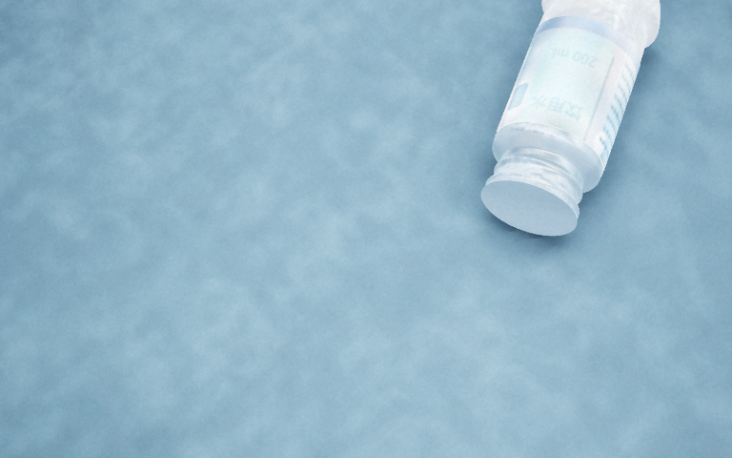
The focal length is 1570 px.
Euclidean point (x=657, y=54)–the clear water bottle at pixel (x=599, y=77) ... 0.074 metres.
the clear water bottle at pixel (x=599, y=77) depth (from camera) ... 0.695 metres.
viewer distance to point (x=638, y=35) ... 0.716 metres.
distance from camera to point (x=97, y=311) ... 0.719 metres.
